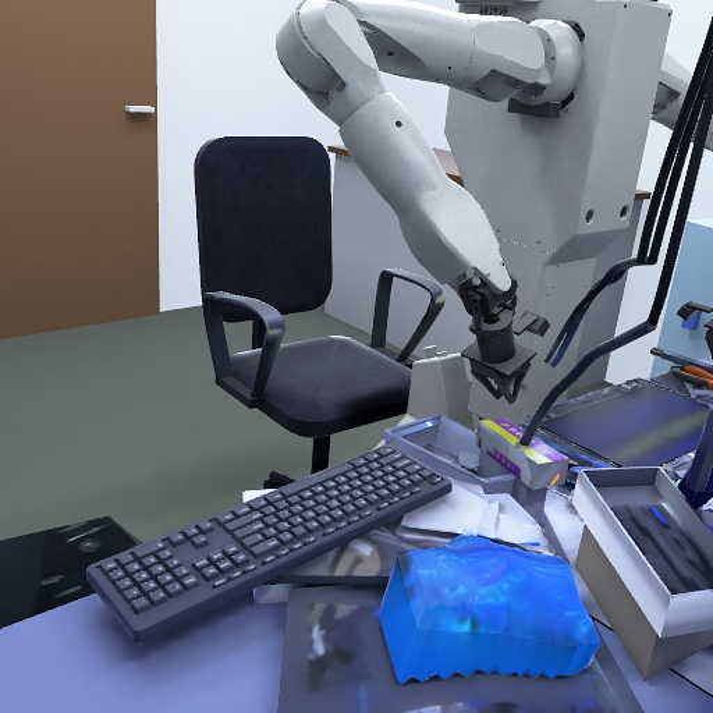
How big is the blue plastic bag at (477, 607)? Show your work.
True size ≈ 22.6 cm
Opposite edges: (380, 612), (581, 603)
Size in pixels = √((581 − 380)² + (612 − 603)²) = 201 px
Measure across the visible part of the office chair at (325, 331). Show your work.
True size ≈ 84.9 cm
Opposite edges: (193, 174), (397, 416)
Size in pixels = √((397 − 193)² + (416 − 174)²) = 317 px
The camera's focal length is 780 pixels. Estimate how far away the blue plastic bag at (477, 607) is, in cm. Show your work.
Distance from the camera = focal length × true size / size in pixels = 780 × 22.6 / 201 = 87.7 cm
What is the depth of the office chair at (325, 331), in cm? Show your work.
Distance from the camera = focal length × true size / size in pixels = 780 × 84.9 / 317 = 208.9 cm
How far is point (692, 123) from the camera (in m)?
0.893
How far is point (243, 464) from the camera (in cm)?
269.7
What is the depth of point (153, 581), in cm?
84.2
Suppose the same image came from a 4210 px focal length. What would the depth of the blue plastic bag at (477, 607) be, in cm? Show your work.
Distance from the camera = focal length × true size / size in pixels = 4210 × 22.6 / 201 = 473.4 cm
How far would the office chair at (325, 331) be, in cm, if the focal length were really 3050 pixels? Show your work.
Distance from the camera = focal length × true size / size in pixels = 3050 × 84.9 / 317 = 816.9 cm
